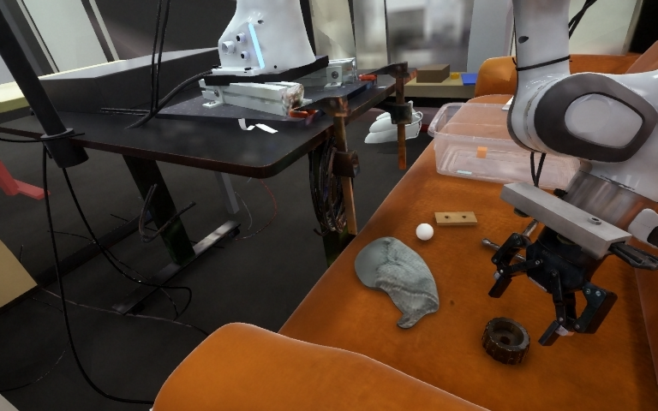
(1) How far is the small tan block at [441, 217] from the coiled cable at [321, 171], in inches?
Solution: approximately 14.4 inches
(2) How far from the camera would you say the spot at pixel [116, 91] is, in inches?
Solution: approximately 32.9 inches
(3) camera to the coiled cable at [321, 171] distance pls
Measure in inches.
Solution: approximately 21.2 inches
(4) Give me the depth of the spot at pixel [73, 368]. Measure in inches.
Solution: approximately 43.2 inches
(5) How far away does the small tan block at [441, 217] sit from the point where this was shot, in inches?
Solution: approximately 30.4 inches
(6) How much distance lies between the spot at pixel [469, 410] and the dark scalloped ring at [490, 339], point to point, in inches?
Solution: approximately 7.0 inches
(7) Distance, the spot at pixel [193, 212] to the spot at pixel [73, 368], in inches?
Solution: approximately 36.6 inches
